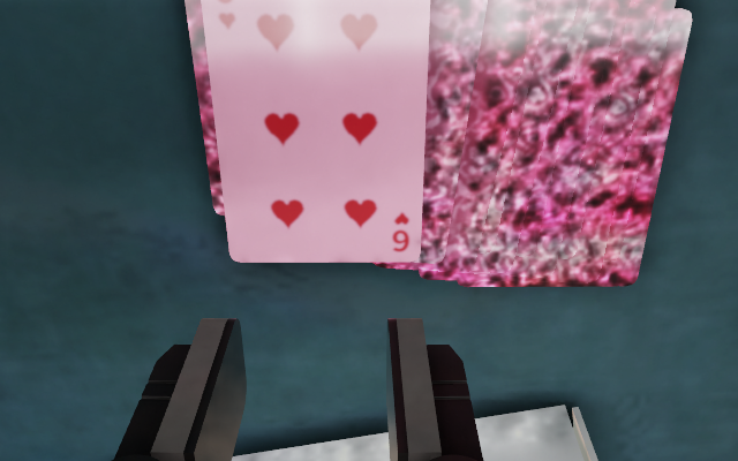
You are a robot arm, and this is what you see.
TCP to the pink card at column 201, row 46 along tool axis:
7.6 cm
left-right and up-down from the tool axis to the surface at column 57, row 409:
10.0 cm left / 8.7 cm down
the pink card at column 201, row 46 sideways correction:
3.2 cm left
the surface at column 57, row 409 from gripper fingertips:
15.7 cm
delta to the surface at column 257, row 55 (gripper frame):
1.8 cm left / 4.2 cm up / 7.5 cm forward
